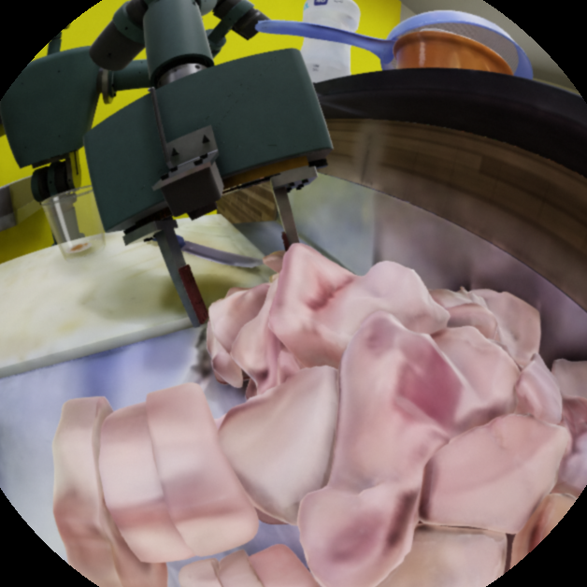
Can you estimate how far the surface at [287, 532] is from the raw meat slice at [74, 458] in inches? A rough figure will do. 4 in
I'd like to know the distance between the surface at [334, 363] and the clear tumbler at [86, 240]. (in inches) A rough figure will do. 12 in
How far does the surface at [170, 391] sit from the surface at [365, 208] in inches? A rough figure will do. 10 in
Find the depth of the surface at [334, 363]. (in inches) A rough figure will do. 4 in
